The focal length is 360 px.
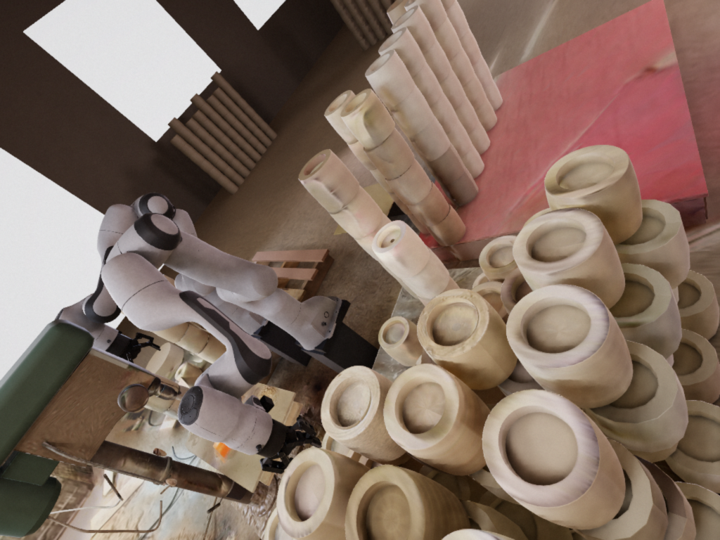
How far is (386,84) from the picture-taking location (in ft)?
3.98

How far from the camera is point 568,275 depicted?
51.4 cm

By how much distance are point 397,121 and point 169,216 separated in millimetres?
918

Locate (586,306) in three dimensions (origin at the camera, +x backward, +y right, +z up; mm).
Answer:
(-460, 290, -46)

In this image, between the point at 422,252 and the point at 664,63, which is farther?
the point at 664,63

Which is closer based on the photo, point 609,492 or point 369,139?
point 609,492

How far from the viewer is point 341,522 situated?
0.54m

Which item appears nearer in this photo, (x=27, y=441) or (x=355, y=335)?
(x=27, y=441)

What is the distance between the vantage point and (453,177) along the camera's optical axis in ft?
4.80

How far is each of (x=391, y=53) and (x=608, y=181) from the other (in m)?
0.92

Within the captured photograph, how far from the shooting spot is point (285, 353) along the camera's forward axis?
1.70 metres

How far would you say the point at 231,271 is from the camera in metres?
1.04

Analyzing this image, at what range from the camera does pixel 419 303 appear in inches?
54.71

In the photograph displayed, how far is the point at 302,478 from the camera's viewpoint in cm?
61.1

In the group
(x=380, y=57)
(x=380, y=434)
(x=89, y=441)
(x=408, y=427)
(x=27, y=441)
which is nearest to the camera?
(x=408, y=427)

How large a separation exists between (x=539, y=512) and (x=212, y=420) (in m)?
0.55

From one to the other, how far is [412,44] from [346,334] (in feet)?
3.50

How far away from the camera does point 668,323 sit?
1.770 feet

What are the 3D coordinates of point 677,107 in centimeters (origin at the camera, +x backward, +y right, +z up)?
(-118.2, 104.3, 53.5)

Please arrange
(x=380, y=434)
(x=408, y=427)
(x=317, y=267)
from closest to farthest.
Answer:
(x=408, y=427) < (x=380, y=434) < (x=317, y=267)

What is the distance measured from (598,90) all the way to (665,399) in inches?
57.22

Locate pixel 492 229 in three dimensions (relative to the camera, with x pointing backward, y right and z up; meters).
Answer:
(-1.377, 0.507, 0.155)

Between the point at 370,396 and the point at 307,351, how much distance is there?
2.584ft
